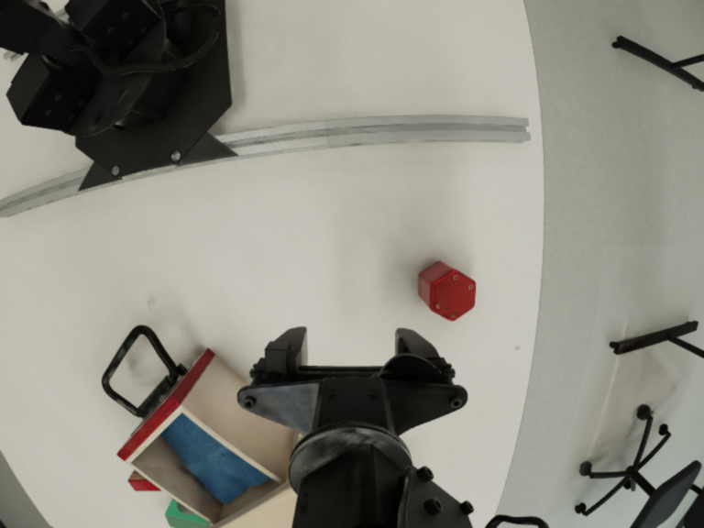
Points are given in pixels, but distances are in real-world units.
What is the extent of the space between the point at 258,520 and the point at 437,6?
1.600 feet

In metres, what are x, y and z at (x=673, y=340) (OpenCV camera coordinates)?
(1.517, 0.361, 1.045)

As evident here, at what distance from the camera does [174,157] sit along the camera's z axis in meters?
0.238

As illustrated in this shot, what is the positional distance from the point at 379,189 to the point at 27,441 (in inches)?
26.19

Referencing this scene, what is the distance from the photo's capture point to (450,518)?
0.070 m

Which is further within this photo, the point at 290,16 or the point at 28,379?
the point at 28,379

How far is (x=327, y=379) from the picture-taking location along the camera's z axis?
136mm

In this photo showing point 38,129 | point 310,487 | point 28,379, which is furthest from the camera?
point 28,379

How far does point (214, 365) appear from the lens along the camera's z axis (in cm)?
28.1

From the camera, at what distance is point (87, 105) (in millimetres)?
163

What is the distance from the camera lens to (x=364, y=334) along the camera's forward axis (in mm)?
301

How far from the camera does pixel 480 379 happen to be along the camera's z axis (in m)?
0.319

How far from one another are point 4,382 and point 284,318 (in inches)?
19.27

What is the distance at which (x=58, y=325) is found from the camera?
283mm

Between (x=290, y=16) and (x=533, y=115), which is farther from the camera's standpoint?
(x=533, y=115)

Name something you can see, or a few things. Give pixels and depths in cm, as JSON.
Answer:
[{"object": "red hexagonal block", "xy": [449, 283], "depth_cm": 25.3}, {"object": "drawer", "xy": [237, 429], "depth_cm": 23.9}]

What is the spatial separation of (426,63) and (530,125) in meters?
0.115

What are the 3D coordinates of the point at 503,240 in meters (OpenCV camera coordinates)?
(0.142, -0.022, 0.293)
